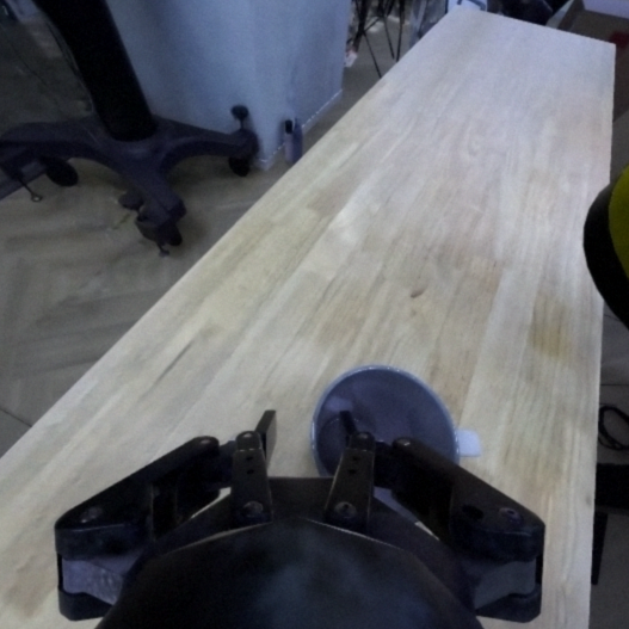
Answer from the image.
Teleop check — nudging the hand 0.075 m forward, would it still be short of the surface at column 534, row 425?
yes

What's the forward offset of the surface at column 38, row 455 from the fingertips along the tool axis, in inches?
2.6 in

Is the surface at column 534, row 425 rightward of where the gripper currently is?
yes

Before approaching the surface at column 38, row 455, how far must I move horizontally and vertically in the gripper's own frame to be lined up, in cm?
left 25.2 cm, down 5.7 cm

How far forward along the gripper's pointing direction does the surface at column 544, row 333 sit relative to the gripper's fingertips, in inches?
6.4 in

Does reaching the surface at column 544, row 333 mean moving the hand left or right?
right

